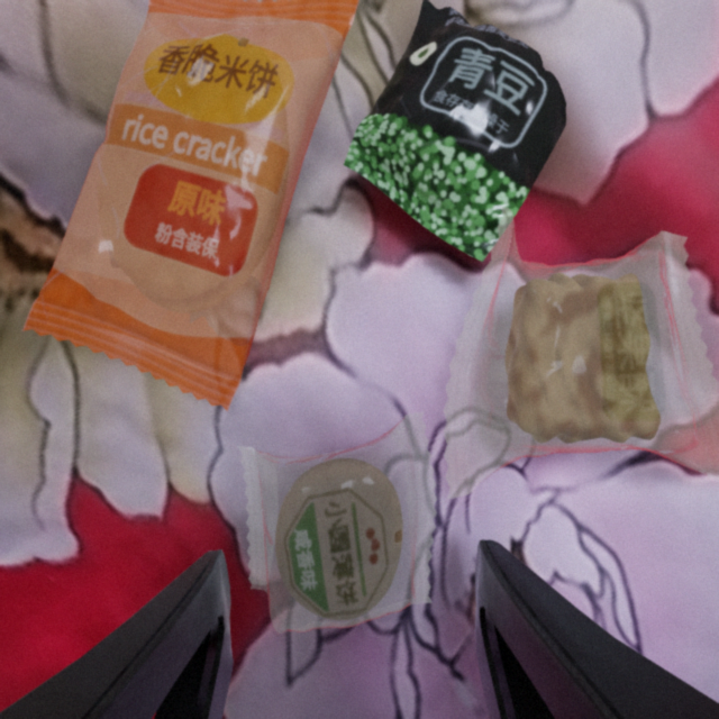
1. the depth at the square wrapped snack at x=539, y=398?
0.096 metres
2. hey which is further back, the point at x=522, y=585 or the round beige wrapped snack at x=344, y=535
the round beige wrapped snack at x=344, y=535
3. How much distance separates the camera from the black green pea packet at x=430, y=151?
0.109 metres
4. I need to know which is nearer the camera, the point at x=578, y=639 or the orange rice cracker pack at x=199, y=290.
the point at x=578, y=639
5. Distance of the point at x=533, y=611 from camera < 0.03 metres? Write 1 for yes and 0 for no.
0
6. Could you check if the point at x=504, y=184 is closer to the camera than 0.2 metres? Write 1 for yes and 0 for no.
1
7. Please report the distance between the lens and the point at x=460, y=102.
0.104 metres
